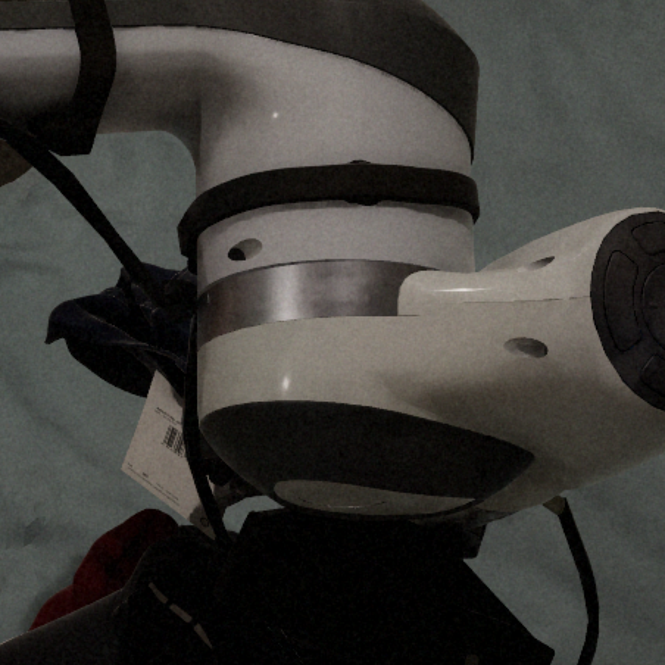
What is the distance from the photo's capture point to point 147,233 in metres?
1.614

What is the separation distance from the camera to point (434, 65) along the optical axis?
0.838 meters

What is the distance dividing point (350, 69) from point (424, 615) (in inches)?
9.08

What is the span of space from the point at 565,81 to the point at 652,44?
2.80 inches

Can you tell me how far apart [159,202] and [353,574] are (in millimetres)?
732

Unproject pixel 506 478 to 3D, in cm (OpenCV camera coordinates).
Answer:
(5.9, 5.0, 83.7)

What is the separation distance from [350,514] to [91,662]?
1.215ft

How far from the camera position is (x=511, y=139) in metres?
1.674

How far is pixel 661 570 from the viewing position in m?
1.445

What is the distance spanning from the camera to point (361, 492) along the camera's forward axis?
0.832 m

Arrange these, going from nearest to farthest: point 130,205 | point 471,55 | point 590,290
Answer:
point 590,290, point 471,55, point 130,205

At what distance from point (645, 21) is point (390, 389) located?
1.000 m

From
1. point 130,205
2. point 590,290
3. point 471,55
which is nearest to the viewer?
point 590,290

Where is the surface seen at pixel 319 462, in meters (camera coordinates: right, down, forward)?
(-0.004, 0.043, 0.808)

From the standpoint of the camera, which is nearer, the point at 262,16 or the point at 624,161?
the point at 262,16

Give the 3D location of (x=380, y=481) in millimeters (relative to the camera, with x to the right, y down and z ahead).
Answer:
(16, 49, 813)

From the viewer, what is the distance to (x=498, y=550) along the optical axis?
1451 millimetres

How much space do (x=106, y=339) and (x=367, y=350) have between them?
440 mm

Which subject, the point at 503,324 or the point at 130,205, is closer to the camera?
the point at 503,324

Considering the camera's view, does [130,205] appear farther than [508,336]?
Yes

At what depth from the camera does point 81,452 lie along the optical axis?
150.9 centimetres

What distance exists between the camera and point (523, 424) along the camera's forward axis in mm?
820

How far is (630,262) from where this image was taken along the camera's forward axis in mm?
809
